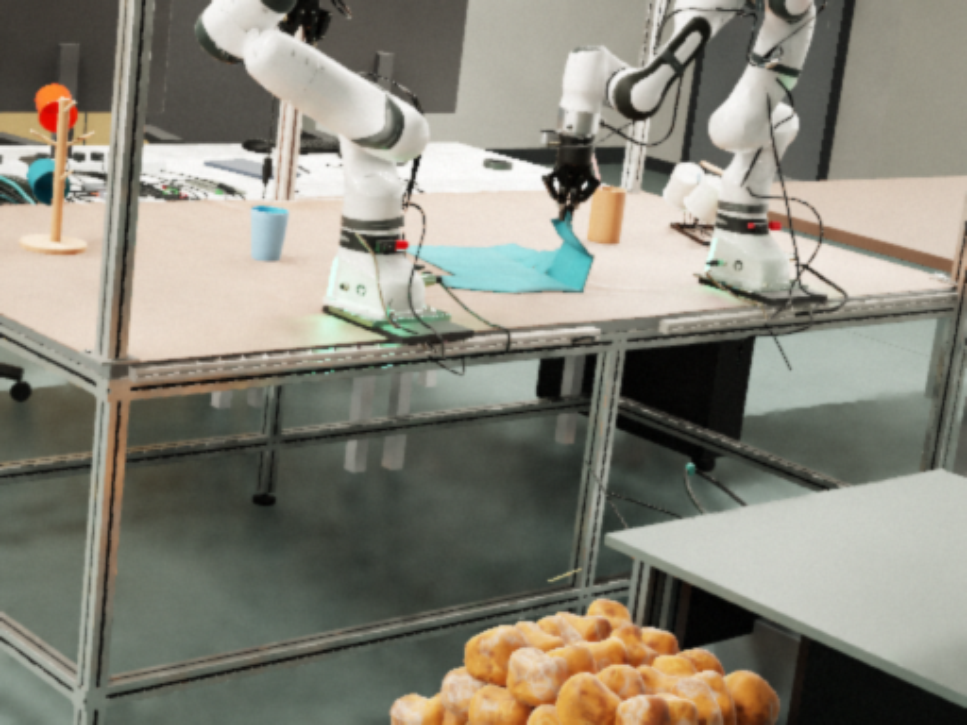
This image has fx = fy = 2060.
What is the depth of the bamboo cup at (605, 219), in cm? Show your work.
Physical span ~ 13.5 cm
Edges: (602, 243), (610, 187)
Span in the image = sqrt((610 - 602)**2 + (243 - 187)**2) = 57 px
Distance from the camera = focal length * physical span / span in the image = 2060 * 13.5 / 57 = 487.9 cm
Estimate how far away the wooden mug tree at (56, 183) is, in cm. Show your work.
Physical span ~ 30.8 cm
Edges: (52, 254), (62, 98)
Span in the image = sqrt((62 - 52)**2 + (254 - 98)**2) = 156 px
Distance from the camera = focal length * physical span / span in the image = 2060 * 30.8 / 156 = 406.7 cm
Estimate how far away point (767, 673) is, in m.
3.61
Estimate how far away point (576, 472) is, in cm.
567.5
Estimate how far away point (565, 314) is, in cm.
408.9
